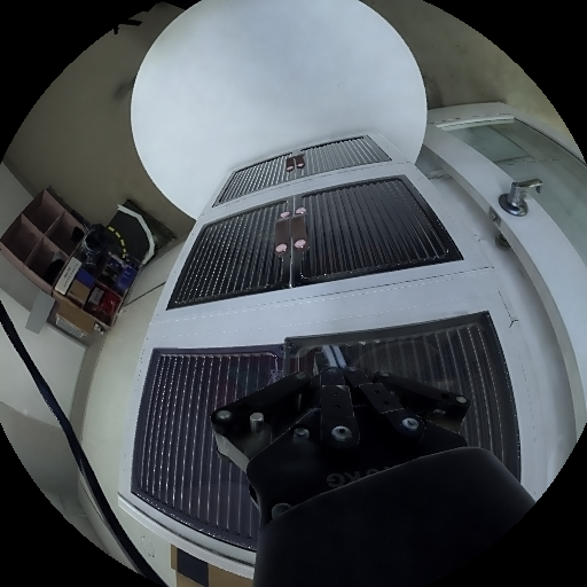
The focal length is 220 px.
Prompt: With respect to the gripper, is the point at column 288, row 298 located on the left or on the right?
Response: Left

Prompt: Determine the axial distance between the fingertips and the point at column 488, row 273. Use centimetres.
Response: 0.8 cm

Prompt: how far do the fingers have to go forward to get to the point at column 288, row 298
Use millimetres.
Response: 73 mm

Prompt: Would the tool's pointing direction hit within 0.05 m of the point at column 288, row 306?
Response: Yep

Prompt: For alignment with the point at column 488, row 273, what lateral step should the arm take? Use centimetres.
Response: Right by 17.7 cm

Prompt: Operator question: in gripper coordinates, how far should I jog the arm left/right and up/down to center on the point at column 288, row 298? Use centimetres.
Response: Left by 2.9 cm; up by 3.4 cm

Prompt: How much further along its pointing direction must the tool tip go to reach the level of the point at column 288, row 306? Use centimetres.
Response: 6.6 cm

